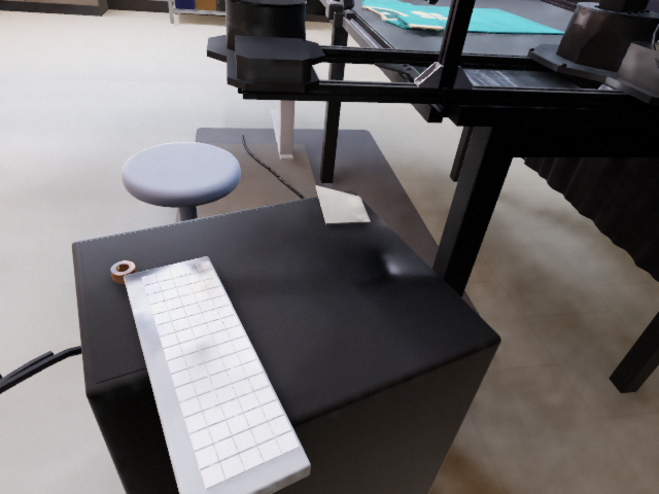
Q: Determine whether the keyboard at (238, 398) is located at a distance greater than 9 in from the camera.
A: Yes
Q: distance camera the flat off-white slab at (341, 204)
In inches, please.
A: 32.6 in
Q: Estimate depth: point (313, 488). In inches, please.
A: 23.6 in
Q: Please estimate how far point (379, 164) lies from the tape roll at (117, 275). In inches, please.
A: 65.1 in
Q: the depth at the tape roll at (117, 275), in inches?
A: 24.0 in
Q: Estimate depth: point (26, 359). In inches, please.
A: 43.2 in
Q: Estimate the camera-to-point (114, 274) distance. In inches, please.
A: 24.0 in
